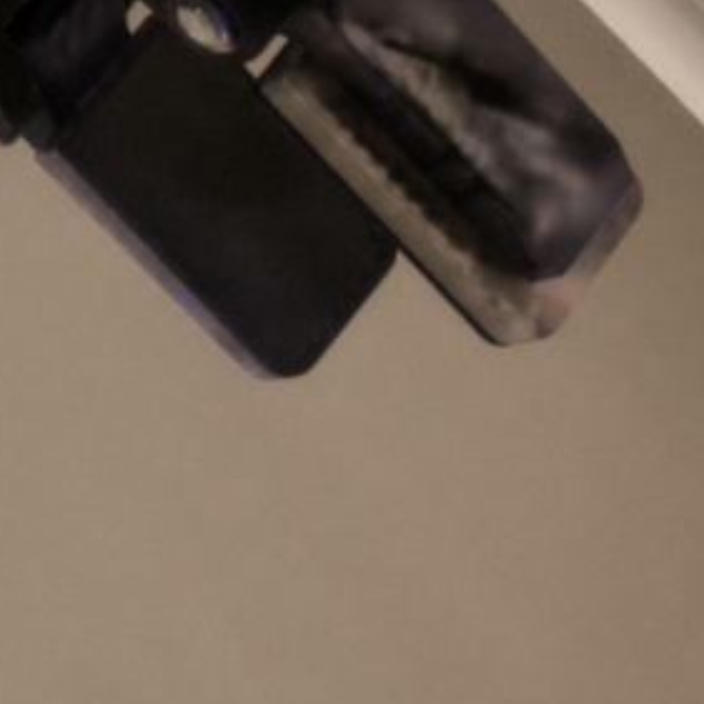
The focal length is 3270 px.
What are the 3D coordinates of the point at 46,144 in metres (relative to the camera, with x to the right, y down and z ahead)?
(-0.032, -0.022, 0.339)

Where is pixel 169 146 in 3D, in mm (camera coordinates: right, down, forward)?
(-19, -21, 340)

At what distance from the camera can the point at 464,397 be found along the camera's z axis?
0.694m

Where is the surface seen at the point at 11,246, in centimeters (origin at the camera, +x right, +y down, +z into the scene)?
(-7.5, -2.3, 72.2)

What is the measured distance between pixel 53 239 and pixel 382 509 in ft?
0.330

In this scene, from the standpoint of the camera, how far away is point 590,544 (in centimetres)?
67.4

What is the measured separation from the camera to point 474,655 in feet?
2.178

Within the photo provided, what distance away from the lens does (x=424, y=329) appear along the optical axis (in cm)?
70.3

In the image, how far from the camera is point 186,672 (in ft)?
2.187

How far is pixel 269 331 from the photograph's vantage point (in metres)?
0.344

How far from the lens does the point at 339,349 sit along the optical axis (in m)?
0.702

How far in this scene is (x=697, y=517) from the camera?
0.676m

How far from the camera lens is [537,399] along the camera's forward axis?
0.692 m
